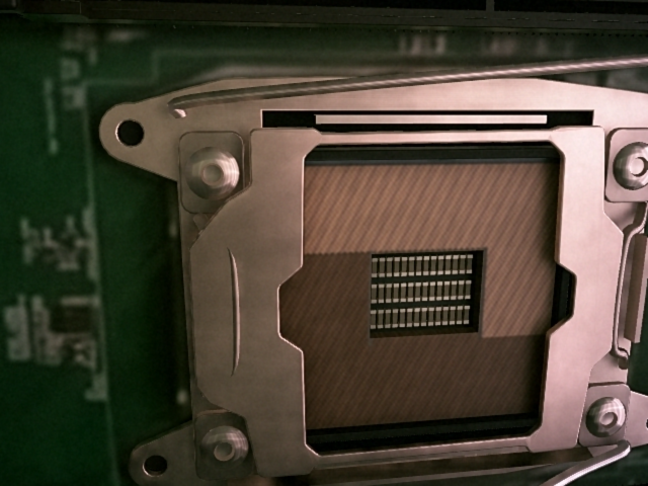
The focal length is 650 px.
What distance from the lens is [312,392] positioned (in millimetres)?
111

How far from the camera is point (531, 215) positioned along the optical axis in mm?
109

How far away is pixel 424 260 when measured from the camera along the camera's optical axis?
0.361 ft

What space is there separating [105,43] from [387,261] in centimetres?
5.6

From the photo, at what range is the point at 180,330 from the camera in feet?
0.35

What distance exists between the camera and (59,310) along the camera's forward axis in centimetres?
10.4

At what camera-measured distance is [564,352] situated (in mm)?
113

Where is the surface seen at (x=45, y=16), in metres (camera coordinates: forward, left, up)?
(0.086, 0.037, 0.030)

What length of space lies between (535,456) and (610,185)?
5.1cm

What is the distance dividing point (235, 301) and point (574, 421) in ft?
0.21

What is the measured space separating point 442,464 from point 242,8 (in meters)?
0.09

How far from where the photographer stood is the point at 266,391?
105 millimetres

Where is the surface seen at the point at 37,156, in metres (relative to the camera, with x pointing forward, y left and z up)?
(0.098, 0.043, 0.013)

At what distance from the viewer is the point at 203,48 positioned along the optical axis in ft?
0.32

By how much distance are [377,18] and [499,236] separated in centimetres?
4.1

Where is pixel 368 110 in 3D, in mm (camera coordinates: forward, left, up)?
(104, -7, 21)

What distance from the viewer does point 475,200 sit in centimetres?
10.7
